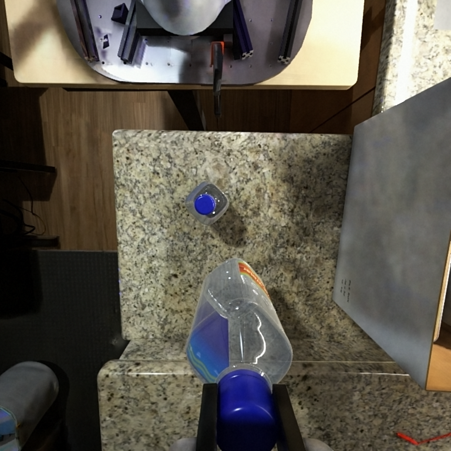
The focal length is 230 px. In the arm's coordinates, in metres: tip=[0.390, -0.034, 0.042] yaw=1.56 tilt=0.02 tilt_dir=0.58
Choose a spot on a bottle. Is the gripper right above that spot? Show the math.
Bottle: pixel (253, 323)
Where the gripper would land: (235, 320)
Offset right in the image ≈ 0.008 m
Offset up in the image ≈ 0.026 m
Image right, in the arm's axes = (cos(yaw), sin(yaw)) = (cos(1.56), sin(1.56)) = (0.011, 1.000)
Image up, in the arm's axes = (-sin(yaw), cos(yaw)) = (-1.000, 0.011)
Move = offset right × image right + offset up × image up = 0.008 × (0.011, 1.000) + 0.026 × (-1.000, 0.011) = (-0.026, 0.008) m
New position = tip + move = (0.390, -0.034) + (-0.026, 0.008) = (0.364, -0.026) m
Distance to move = √((-0.026)² + 0.008²) = 0.027 m
Lined up (within 0.02 m)? 0.027 ≥ 0.02, so no
